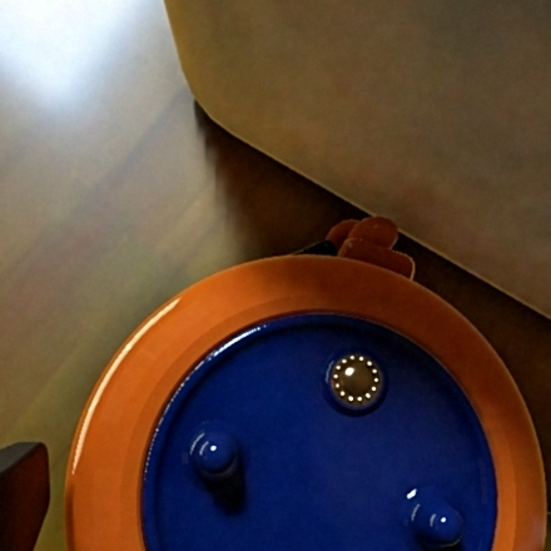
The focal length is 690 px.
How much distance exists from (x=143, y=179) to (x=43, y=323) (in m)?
0.037

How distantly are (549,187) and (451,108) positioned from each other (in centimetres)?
2.0

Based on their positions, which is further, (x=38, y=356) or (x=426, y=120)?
(x=38, y=356)

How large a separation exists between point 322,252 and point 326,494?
4.8 cm

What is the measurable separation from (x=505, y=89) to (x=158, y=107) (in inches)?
3.65

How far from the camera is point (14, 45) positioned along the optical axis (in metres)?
0.159

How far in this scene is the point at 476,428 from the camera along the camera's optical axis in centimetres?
11.0

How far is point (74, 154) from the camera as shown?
154 millimetres

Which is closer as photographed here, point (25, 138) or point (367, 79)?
point (367, 79)

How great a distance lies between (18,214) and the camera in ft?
0.489

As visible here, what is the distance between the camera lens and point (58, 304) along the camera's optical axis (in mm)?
145

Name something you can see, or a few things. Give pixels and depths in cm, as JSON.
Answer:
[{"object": "orange-rimmed blue disc", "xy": [322, 537], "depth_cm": 10.6}]

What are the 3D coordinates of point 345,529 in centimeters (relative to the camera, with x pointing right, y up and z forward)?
(1.1, -3.9, 10.6)

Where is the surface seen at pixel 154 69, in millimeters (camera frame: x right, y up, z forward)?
(-28, 48, 160)

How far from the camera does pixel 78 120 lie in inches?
6.13

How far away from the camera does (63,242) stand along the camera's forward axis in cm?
14.8

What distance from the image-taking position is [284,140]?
137 mm
